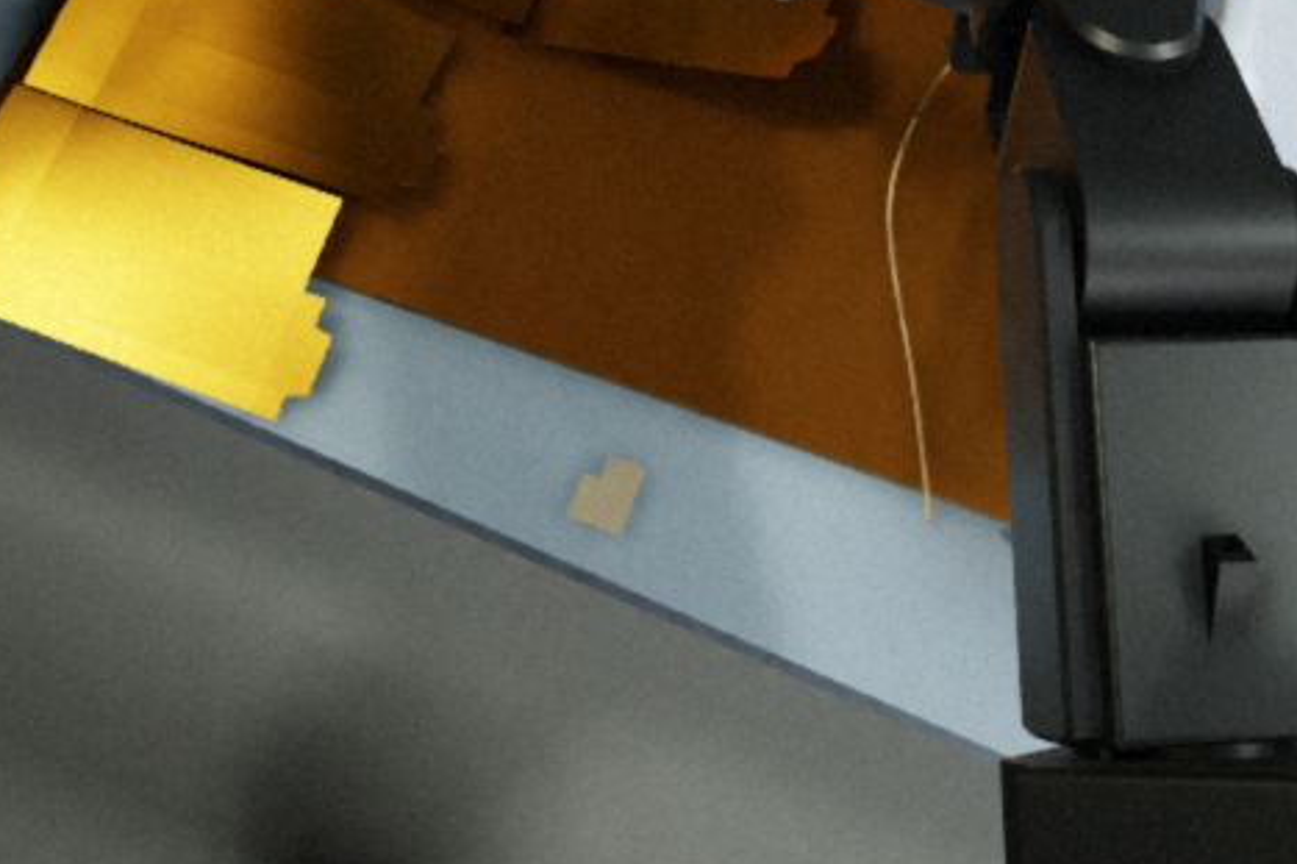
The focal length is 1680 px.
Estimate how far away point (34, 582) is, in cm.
127.1
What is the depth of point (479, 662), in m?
1.29
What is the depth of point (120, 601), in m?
1.27
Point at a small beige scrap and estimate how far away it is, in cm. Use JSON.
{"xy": [609, 495], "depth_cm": 60.0}
